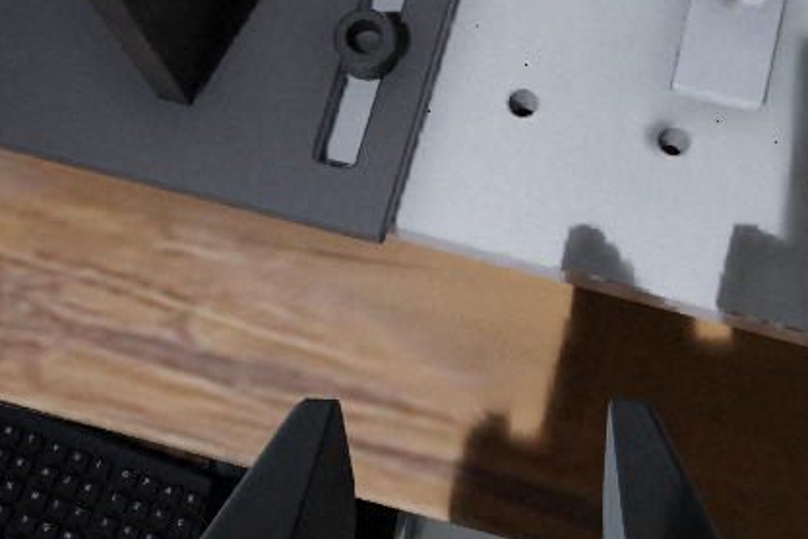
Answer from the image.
Q1. how far r the fingers from the spot at 347,299
A1. Roughly 10.7 cm

Q2. Estimate the distance between the fingertips and the spot at 181,183.
A2. Roughly 10.4 cm

